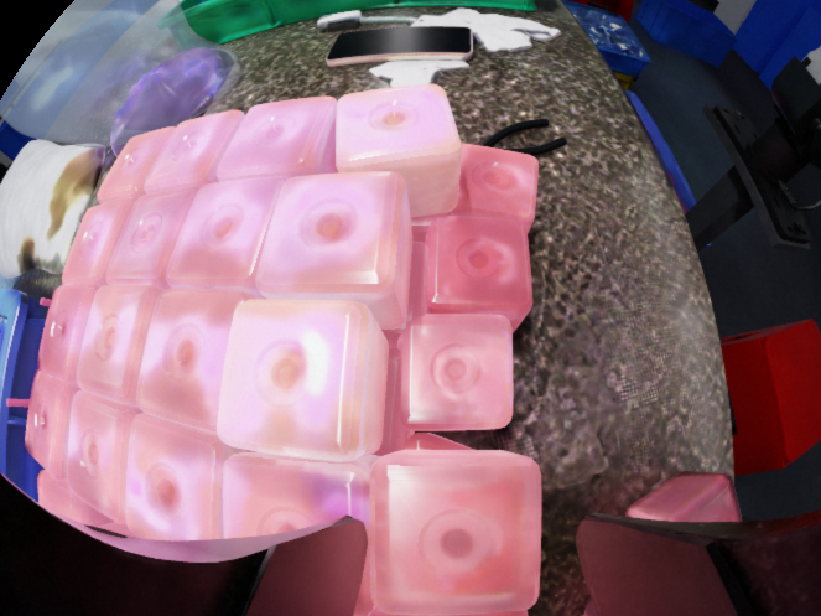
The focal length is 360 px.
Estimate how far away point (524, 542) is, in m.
0.10
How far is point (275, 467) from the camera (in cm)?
10.6
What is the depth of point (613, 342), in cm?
22.9
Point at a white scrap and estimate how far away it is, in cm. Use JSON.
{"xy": [490, 26], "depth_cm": 30.6}
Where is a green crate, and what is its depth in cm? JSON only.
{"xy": [256, 17], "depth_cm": 29.3}
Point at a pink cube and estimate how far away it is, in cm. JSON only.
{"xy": [443, 347], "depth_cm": 17.0}
